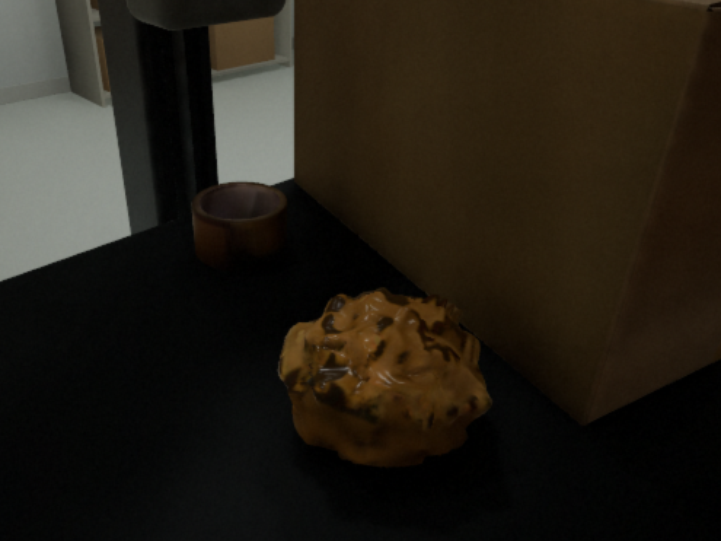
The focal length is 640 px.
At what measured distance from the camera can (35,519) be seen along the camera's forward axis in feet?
1.088

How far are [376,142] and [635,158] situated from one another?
0.809ft

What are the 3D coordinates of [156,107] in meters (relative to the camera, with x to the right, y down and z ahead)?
(-0.257, -0.206, 0.779)

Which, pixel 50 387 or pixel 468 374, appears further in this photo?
pixel 50 387

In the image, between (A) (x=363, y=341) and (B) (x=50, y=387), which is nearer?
(A) (x=363, y=341)

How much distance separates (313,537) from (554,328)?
0.635 ft

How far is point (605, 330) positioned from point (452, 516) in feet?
0.447

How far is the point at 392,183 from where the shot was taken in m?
0.530

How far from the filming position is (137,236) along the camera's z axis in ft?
1.917

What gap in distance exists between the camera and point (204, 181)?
894 mm

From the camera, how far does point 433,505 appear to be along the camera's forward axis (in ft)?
1.172

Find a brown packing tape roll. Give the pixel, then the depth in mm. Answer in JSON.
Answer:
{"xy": [238, 210], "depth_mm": 595}

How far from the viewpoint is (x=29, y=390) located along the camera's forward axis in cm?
41.0

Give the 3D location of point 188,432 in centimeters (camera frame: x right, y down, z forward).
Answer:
(-10.6, 9.8, 38.9)

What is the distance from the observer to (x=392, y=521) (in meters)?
0.347

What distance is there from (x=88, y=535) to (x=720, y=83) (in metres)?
0.384

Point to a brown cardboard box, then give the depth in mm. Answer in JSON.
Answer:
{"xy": [656, 169], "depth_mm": 323}

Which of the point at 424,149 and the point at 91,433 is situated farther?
the point at 424,149

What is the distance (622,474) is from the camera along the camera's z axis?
38.5cm
